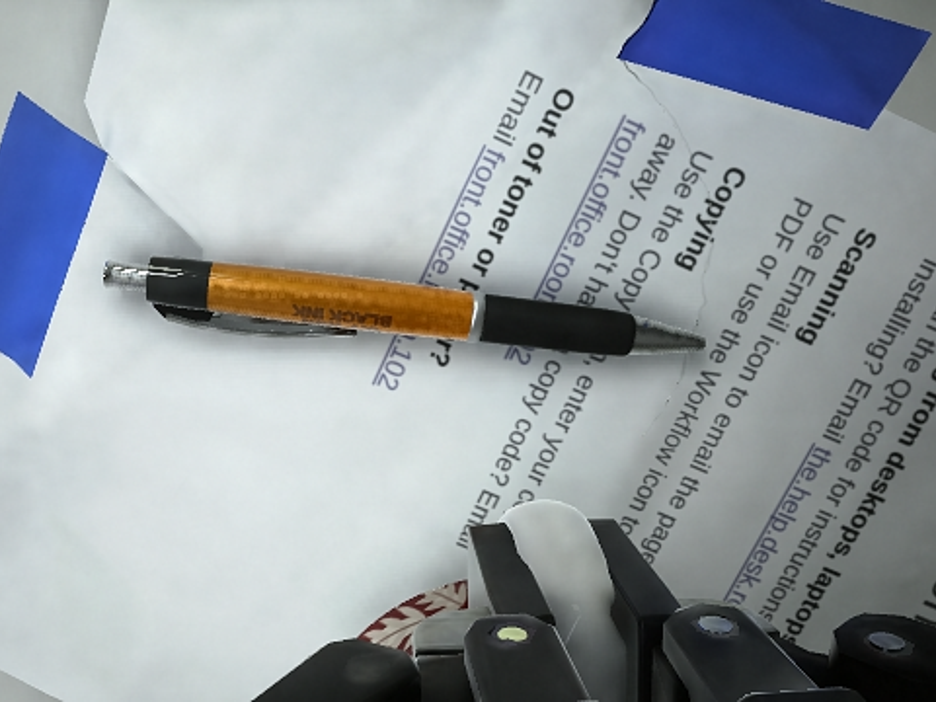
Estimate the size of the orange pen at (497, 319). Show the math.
True size ≈ 11.6 cm
Opposite edges: (208, 285), (705, 344)
Apparent size = √((705 − 208)² + (344 − 285)²) = 500 px
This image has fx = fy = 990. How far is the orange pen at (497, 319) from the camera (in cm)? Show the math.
Distance = focal length × true size / apparent size = 990 × 11.6 / 500 = 23.0 cm
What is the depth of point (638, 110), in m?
0.227
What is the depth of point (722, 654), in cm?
11.6
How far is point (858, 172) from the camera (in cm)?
23.0
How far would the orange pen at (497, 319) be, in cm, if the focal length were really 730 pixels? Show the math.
Distance = focal length × true size / apparent size = 730 × 11.6 / 500 = 16.9 cm
